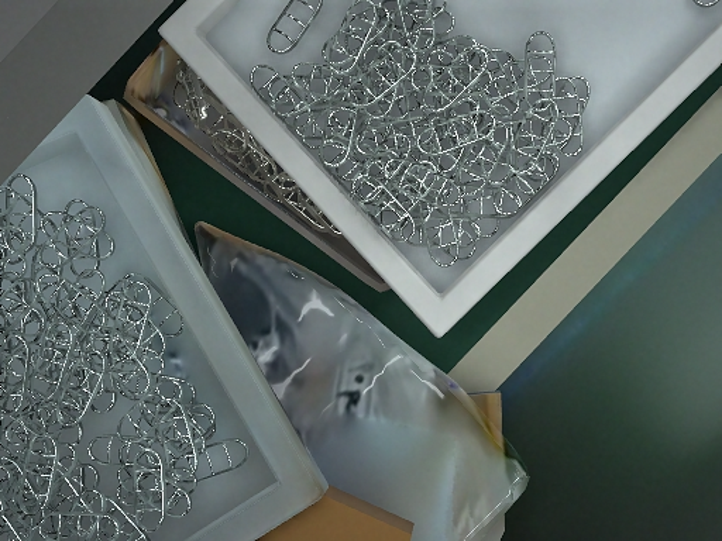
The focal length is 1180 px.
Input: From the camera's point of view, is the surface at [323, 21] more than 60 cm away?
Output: Yep
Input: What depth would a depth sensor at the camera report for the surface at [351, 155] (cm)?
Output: About 81.2 cm
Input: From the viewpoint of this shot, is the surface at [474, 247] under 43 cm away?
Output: Nope
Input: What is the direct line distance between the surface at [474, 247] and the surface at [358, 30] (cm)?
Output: About 16.9 cm
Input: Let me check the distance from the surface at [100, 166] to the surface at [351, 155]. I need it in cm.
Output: About 16.9 cm
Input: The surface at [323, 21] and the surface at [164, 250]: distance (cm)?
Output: About 19.6 cm
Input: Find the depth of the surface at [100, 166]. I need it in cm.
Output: About 77.5 cm
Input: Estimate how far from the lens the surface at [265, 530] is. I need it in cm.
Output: About 75.4 cm
